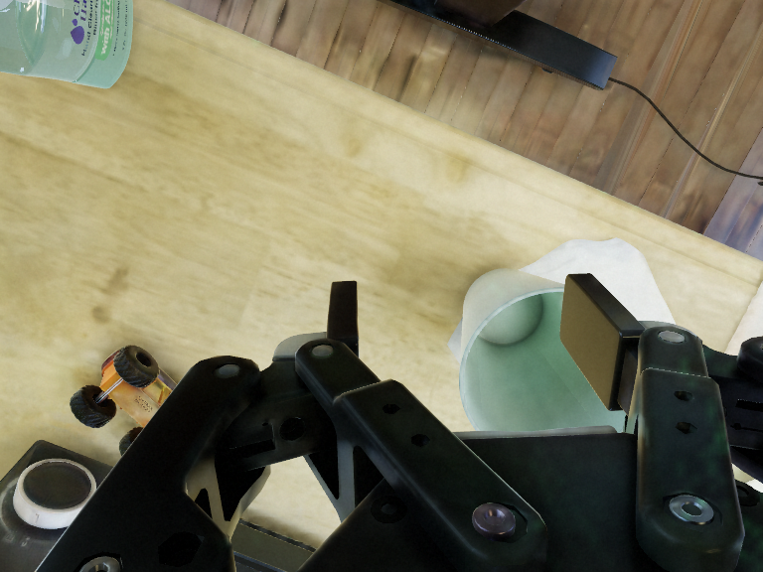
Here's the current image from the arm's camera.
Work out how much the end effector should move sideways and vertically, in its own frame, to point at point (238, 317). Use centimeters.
10.9 cm to the left, 10.6 cm down.
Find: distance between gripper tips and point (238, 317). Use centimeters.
25.4 cm.
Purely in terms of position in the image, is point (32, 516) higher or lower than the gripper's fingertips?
Lower.
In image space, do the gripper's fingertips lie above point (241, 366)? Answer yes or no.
Yes.
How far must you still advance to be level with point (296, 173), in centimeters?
21.7 cm.
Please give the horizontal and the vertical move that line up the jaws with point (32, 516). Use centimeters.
21.2 cm to the left, 17.7 cm down.
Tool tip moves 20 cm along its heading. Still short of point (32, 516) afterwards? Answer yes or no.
No.
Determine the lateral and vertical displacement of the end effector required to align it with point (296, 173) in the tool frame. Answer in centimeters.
6.6 cm to the left, 1.2 cm down.
